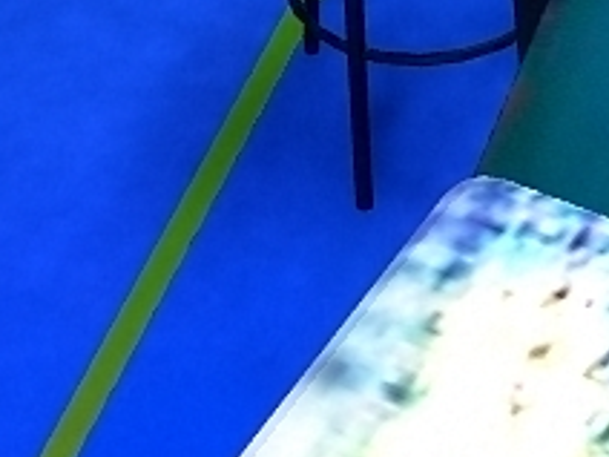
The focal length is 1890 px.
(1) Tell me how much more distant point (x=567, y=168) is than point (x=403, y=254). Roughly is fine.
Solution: About 0.23 m
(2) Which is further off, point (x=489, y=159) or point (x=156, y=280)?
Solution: Point (x=156, y=280)
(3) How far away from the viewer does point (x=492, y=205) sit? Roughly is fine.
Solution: About 0.61 m
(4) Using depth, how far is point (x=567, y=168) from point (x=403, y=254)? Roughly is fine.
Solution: About 0.25 m
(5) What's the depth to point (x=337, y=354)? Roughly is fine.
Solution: About 0.58 m
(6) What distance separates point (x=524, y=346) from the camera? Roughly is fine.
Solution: About 0.57 m
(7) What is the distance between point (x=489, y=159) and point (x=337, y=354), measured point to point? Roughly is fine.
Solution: About 0.29 m
